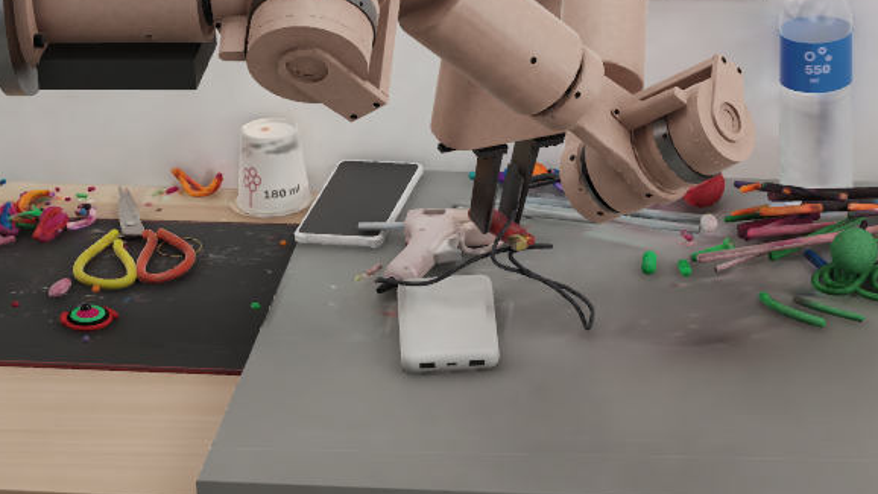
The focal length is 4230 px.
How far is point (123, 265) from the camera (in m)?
3.696
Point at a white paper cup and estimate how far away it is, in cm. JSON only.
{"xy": [258, 195], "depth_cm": 376.8}
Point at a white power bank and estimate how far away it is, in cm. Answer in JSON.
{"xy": [459, 341], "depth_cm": 344.5}
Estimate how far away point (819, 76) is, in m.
3.596
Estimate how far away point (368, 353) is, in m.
3.480
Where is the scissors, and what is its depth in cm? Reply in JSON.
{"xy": [126, 209], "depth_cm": 377.7}
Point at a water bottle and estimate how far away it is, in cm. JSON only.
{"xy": [824, 38], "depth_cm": 358.0}
